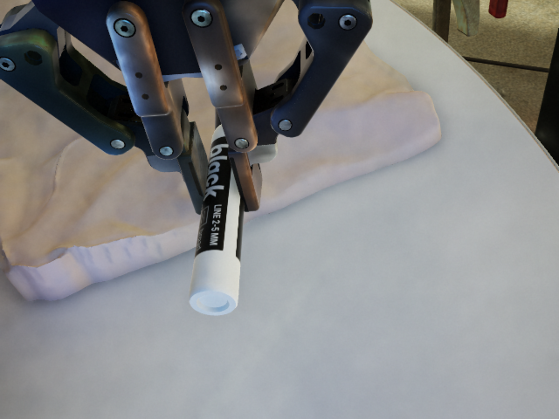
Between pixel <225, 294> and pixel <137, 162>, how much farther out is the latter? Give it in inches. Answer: about 5.0in
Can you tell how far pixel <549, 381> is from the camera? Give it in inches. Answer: about 10.4in
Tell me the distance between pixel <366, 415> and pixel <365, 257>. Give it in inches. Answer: about 3.2in
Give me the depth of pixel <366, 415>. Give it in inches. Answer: about 10.5in
